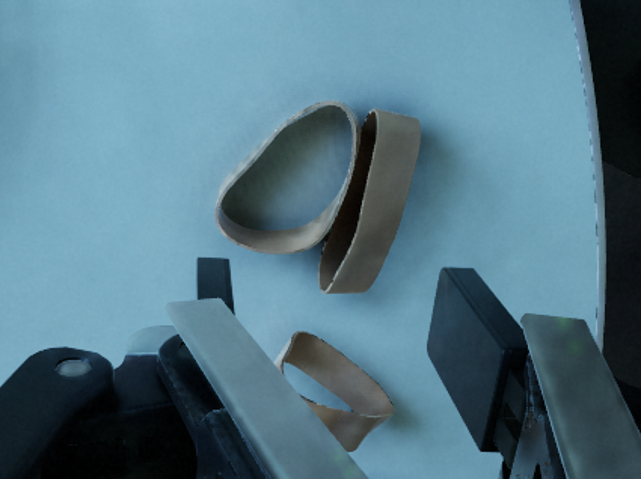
Find the depth of the rubber band @ (383,196).
(a) 45.5 centimetres (b) 21.7 centimetres (c) 10.4 centimetres
Answer: (b)
Find the depth of the point at (635,149).
(a) 184.1 centimetres (b) 114.6 centimetres (c) 71.3 centimetres (d) 44.4 centimetres
Answer: (d)
Find the depth of the point at (335,32).
(a) 14.1 centimetres (b) 6.0 centimetres (c) 21.7 centimetres (d) 9.2 centimetres
Answer: (c)
Which way should you move, and how far in each direction, so you point directly at the rubber band @ (383,196)?
(a) right 2.2 centimetres, up 0.7 centimetres (b) left 2.2 centimetres, up 0.7 centimetres
Answer: (a)
